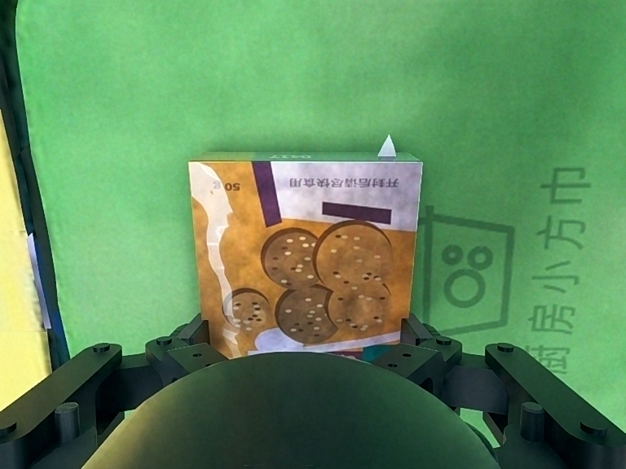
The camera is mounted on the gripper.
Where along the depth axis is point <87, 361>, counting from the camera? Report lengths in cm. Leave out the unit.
12.8
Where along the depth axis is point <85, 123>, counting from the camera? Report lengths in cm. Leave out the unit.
17.5
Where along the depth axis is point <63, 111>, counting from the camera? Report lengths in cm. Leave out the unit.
17.4
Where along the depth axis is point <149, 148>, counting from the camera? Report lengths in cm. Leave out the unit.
17.9
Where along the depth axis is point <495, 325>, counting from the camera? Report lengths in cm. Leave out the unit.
20.6
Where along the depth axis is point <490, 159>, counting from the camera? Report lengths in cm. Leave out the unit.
18.1
